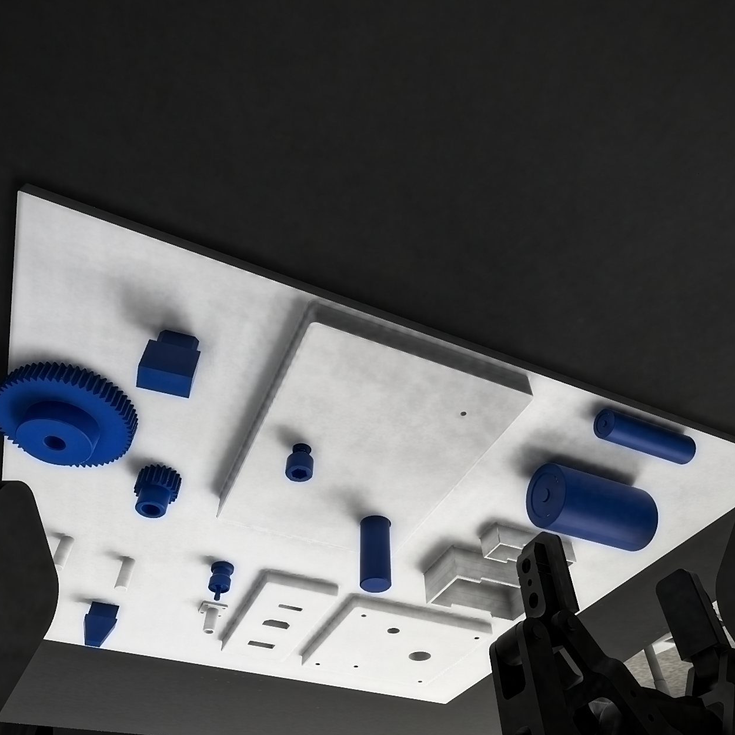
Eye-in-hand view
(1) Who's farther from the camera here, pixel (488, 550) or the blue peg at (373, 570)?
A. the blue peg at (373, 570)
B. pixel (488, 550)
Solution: B.
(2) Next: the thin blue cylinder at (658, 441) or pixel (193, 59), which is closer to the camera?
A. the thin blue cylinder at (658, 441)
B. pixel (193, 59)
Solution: B.
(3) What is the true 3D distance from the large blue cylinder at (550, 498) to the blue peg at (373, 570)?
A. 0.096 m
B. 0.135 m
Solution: A.
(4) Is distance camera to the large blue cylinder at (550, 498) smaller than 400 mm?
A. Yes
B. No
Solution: A.
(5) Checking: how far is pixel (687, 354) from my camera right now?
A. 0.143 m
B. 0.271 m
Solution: B.
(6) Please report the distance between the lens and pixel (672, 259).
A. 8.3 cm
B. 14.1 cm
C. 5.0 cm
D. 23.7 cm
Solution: D.
